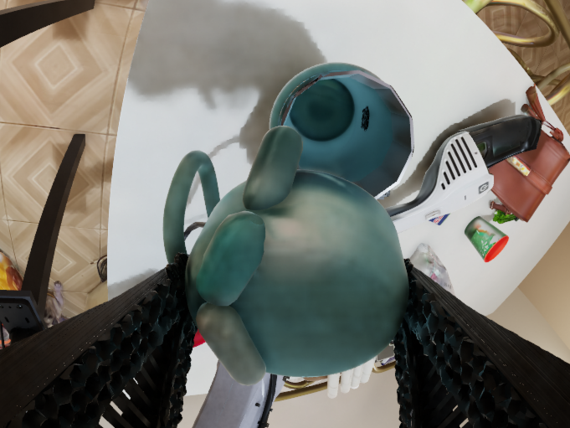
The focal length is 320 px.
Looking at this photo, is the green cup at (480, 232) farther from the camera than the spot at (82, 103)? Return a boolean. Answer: false
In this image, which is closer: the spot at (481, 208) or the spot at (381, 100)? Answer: The spot at (381, 100).
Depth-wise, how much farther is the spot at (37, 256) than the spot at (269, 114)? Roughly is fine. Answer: My estimate is 17 centimetres.
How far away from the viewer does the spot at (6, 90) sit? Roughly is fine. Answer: I'd say 71 centimetres.
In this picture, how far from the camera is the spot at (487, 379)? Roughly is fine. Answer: It's 4 centimetres away.
